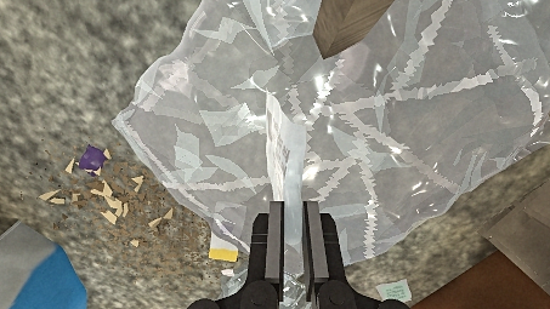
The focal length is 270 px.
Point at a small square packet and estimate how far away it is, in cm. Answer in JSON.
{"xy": [392, 293], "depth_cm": 38.4}
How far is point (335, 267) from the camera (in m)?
0.10
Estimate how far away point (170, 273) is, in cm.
37.4
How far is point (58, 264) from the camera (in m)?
0.35
